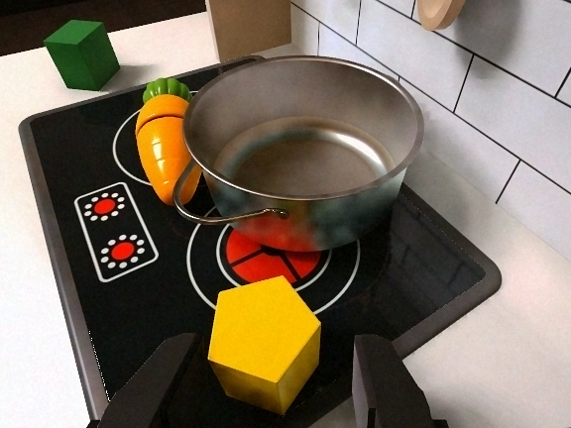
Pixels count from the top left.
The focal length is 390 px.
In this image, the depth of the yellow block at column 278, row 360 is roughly 0.127 metres.
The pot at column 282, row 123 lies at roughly 0.263 metres from the camera.
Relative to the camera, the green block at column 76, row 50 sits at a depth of 0.292 metres.
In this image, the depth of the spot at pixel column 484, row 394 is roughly 0.155 metres.
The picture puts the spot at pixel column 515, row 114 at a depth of 0.188 metres.
